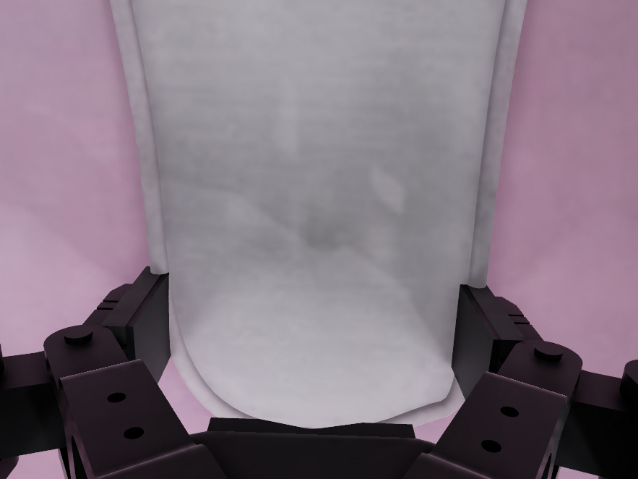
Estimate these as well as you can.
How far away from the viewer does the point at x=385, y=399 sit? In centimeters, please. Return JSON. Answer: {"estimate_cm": 14.7}
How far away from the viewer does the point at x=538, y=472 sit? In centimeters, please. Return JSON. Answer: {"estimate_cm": 7.0}
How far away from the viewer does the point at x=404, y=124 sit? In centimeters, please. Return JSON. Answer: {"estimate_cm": 13.1}
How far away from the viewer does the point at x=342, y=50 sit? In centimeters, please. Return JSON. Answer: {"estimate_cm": 12.7}
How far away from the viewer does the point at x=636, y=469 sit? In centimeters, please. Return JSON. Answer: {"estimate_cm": 10.1}
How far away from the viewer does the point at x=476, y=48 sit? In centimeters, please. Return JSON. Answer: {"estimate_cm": 12.8}
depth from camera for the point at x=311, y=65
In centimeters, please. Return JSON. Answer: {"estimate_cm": 12.8}
